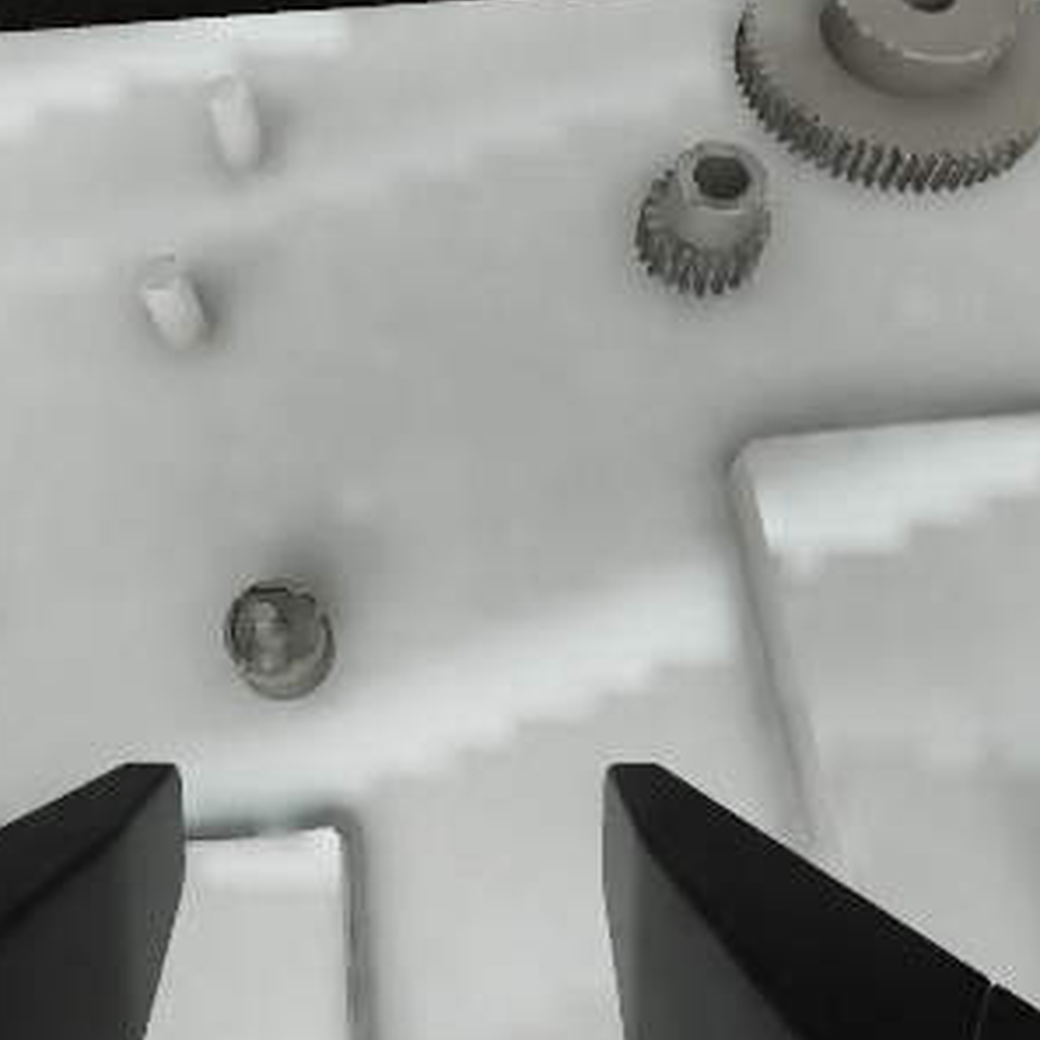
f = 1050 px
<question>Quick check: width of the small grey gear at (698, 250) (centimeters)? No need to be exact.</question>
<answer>Roughly 2 cm.</answer>
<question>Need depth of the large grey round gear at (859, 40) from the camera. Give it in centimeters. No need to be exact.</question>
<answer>Roughly 19 cm.</answer>
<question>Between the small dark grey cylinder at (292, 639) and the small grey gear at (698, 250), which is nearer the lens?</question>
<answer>The small dark grey cylinder.</answer>
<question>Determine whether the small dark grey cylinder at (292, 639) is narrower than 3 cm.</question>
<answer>Yes.</answer>
